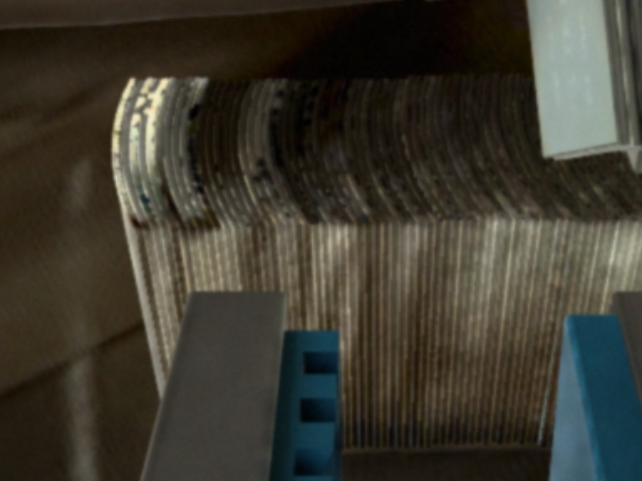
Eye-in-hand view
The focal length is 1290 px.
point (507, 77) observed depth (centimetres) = 41
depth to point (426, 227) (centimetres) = 37
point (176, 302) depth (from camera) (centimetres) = 40
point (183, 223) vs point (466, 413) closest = point (183, 223)
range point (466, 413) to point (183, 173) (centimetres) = 13
